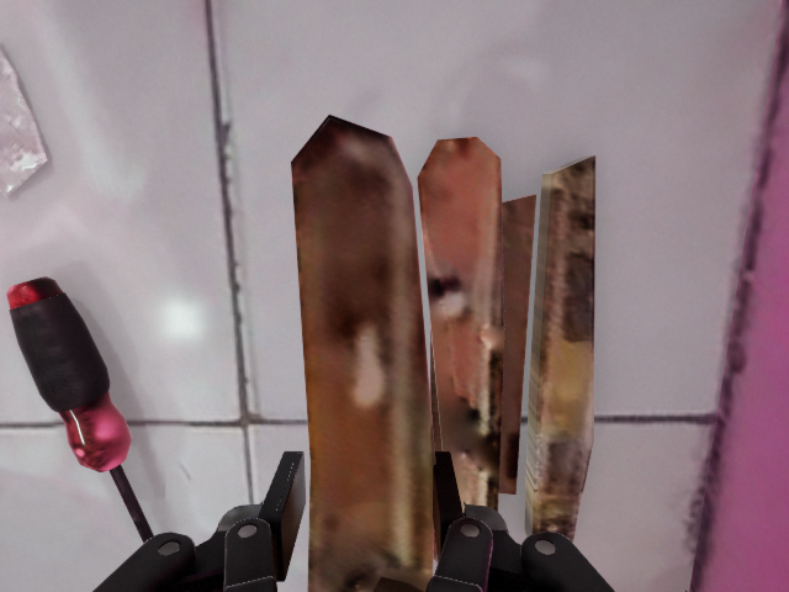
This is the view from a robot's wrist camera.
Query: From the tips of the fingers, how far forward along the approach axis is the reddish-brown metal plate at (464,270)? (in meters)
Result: about 0.09 meters
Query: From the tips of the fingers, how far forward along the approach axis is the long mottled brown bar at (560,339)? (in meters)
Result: about 0.09 meters
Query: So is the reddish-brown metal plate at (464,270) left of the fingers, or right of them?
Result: right
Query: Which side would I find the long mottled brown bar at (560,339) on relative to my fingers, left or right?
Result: right
